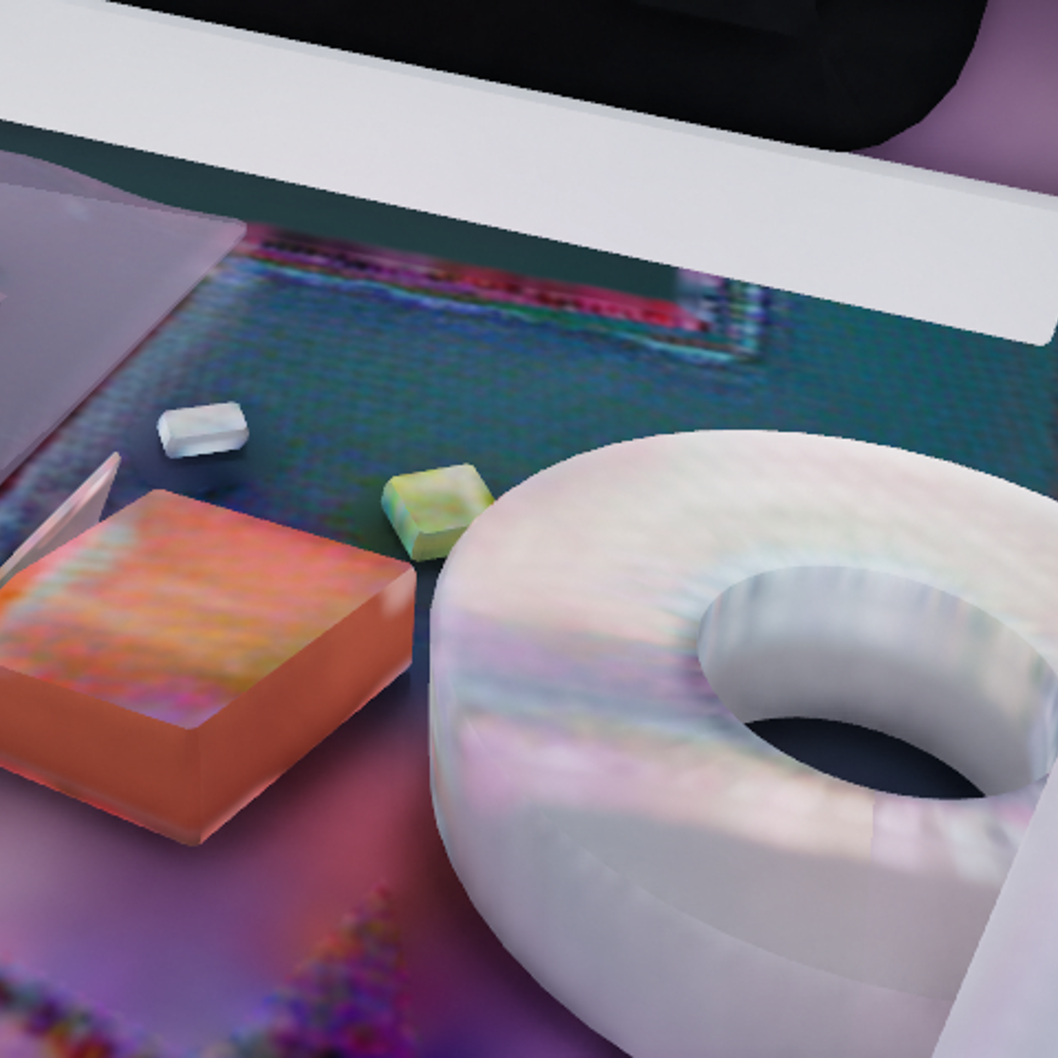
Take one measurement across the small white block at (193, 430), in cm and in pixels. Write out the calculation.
Real span ~ 1.2 cm
Endpoints: (161, 435), (246, 423)
Span in pixels = sqrt((246 - 161)**2 + (435 - 423)**2) = 86 px
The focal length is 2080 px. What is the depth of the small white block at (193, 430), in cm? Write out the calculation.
Distance = focal length * real span / span in pixels = 2080 * 1.2 / 86 = 29.0 cm
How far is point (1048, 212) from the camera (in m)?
0.210
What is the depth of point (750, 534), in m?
0.247
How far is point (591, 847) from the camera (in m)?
0.204
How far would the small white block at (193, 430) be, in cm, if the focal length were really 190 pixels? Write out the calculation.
Distance = focal length * real span / span in pixels = 190 * 1.2 / 86 = 2.7 cm
